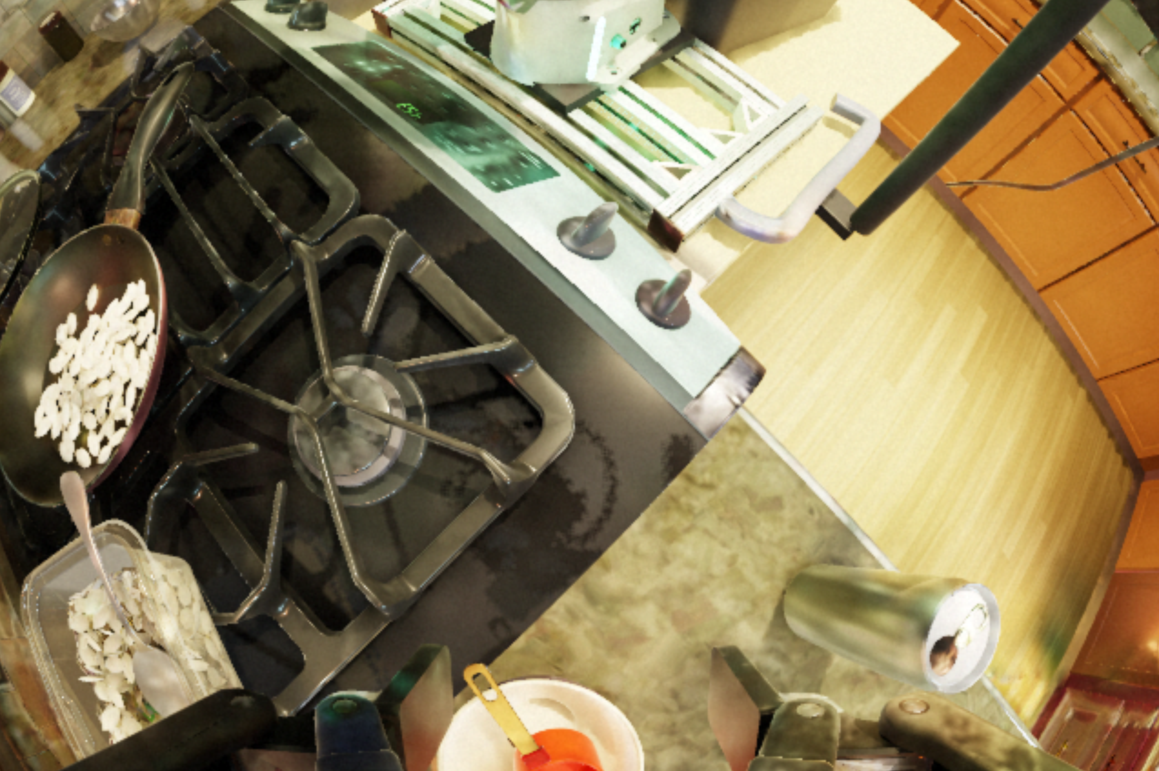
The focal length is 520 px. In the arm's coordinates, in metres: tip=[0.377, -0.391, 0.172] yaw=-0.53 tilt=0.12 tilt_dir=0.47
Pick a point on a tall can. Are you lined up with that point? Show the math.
Tall can: at (826, 610)
Going straight down, the gripper lands at: (560, 582)
Error right in the image ≈ 0.151 m
Error up in the image ≈ -0.016 m
Image right, in the arm's axes = (cos(yaw), sin(yaw)) = (cos(-0.53), sin(-0.53)) = (0.863, -0.506)
Image up, in the arm's axes = (-sin(yaw), cos(yaw)) = (0.506, 0.863)
Move = error right × image right + error up × image up = 0.151 × (0.863, -0.506) + (-0.016) × (0.506, 0.863) = (0.122, -0.090) m
Target = tip + move = (0.377, -0.391) + (0.122, -0.090) = (0.499, -0.481) m
Length of the move = √(0.122² + (-0.090)²) = 0.152 m
Lined up (within 0.02 m)? 0.152 ≥ 0.02, so no
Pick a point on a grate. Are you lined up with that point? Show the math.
Grate: at (554, 408)
Going straight down, the gripper lands at: (560, 582)
Error right in the image ≈ -0.005 m
Error up in the image ≈ 0.107 m
Image right, in the arm's axes = (cos(yaw), sin(yaw)) = (cos(-0.53), sin(-0.53)) = (0.863, -0.506)
Image up, in the arm's axes = (-sin(yaw), cos(yaw)) = (0.506, 0.863)
Move = error right × image right + error up × image up = -0.005 × (0.863, -0.506) + 0.107 × (0.506, 0.863) = (0.050, 0.095) m
Target = tip + move = (0.377, -0.391) + (0.050, 0.095) = (0.427, -0.296) m
Length of the move = √(0.050² + 0.095²) = 0.107 m
Lined up (within 0.02 m)? 0.107 ≥ 0.02, so no
